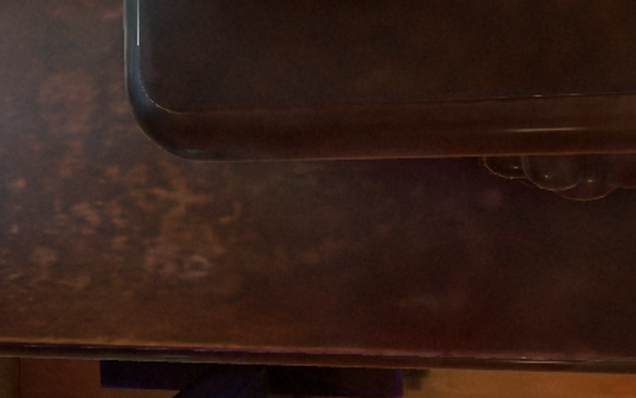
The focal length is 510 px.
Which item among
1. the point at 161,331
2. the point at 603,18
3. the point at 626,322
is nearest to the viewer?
the point at 603,18

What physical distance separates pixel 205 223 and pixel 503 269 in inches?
5.47

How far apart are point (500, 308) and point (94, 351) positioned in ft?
0.645

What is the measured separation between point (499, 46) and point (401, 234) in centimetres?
13.5

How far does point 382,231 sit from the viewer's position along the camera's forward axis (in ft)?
0.756

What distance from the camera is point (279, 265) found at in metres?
0.242

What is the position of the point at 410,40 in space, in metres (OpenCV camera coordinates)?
(0.020, -0.034, 0.107)

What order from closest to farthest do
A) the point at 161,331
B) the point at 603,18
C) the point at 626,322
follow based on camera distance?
1. the point at 603,18
2. the point at 626,322
3. the point at 161,331

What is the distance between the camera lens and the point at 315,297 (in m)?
0.239

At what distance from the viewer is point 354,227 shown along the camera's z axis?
23.3 cm

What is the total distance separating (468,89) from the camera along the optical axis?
4.10 inches

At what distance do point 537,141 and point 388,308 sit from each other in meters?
0.139

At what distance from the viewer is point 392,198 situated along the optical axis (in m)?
0.229

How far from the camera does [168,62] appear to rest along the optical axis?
121mm

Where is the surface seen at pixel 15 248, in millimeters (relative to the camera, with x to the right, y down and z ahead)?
(-150, 24, 275)

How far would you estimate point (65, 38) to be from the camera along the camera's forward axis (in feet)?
0.874

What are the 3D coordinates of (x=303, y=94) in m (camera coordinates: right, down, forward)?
(-0.003, -0.023, 0.113)

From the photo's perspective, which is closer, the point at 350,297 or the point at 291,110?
the point at 291,110

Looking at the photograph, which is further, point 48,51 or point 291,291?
point 48,51

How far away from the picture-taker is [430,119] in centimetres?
10.9

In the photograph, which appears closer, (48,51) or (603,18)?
(603,18)

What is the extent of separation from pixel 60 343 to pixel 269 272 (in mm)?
113

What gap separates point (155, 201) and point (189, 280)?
0.136ft
